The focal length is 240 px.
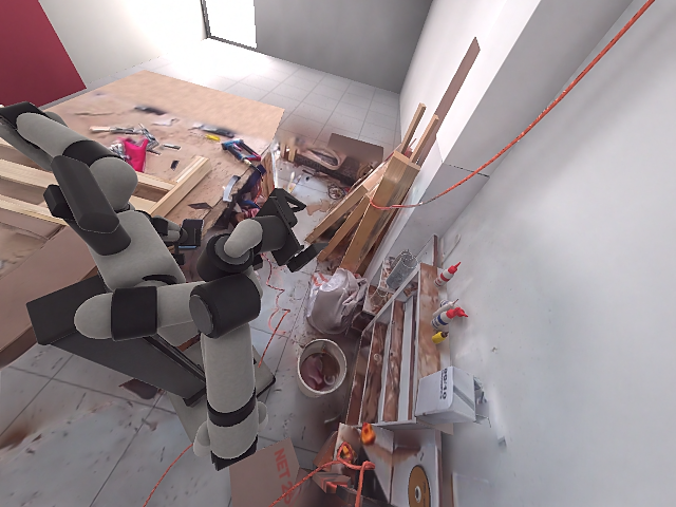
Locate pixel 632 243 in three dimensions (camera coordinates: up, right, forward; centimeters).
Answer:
(1.7, 48.4, 38.7)

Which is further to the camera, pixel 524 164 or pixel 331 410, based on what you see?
pixel 331 410

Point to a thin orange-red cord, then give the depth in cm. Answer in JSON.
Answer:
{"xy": [362, 467], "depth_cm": 42.6}

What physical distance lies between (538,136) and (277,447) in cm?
175.9

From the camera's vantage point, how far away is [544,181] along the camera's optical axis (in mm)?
616

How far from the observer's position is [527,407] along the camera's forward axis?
0.470 meters

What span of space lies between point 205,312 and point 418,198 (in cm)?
98.3

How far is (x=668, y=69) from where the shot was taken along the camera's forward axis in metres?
0.418

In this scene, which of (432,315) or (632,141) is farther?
(432,315)

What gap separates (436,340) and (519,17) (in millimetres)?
930

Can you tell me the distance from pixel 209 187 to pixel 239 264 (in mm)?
1091

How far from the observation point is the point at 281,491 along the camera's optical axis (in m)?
1.168

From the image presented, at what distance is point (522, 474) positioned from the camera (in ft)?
1.441

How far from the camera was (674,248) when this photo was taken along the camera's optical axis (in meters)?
0.336

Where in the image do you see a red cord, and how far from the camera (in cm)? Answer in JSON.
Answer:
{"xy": [649, 3], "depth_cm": 43.6}

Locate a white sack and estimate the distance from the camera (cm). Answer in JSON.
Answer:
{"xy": [324, 303], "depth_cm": 162.4}

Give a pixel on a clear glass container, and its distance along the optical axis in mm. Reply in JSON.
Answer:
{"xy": [396, 273], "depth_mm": 1130}

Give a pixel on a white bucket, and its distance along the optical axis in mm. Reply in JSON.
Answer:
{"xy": [314, 377], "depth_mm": 1433}

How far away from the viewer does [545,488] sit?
39.6 cm

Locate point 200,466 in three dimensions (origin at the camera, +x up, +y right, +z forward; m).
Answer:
(-1.131, -0.733, 1.251)

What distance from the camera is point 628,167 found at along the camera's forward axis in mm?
429

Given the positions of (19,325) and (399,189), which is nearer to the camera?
(19,325)
